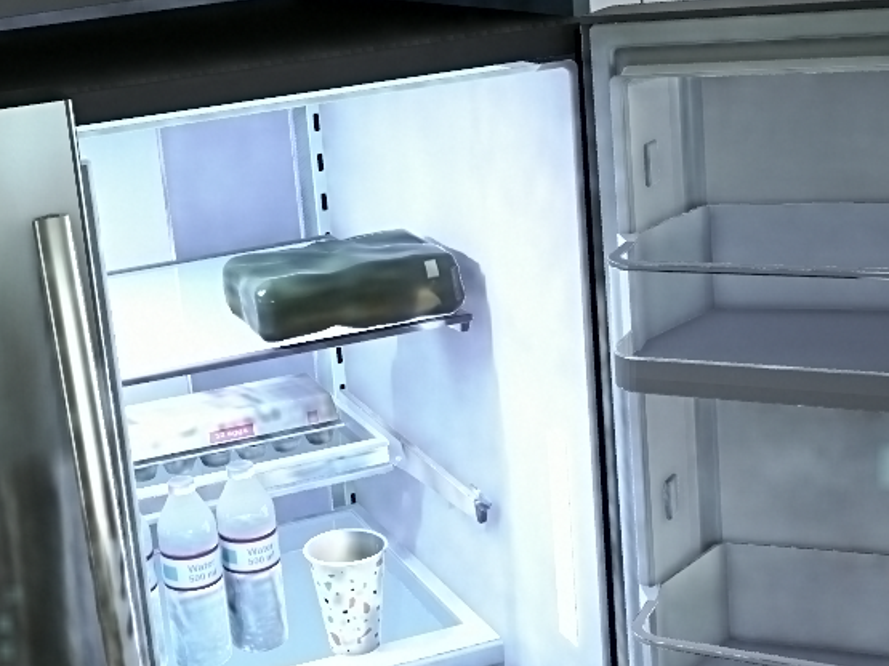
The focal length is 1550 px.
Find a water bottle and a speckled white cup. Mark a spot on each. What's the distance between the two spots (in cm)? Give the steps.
Water bottle: at (245, 577), depth: about 163.1 cm
Speckled white cup: at (354, 549), depth: about 166.2 cm
Gap across the image: about 11.8 cm
Depth gap = 166.2 - 163.1 = 3.1 cm
Total distance = sqrt(gap across the image^2 + depth gap^2) = sqrt(11.8^2 + 3.1^2) = 12.2 cm
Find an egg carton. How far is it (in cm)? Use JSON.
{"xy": [212, 434], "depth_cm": 170.4}
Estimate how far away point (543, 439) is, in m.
1.447
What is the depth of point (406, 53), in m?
1.229
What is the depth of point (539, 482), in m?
1.474
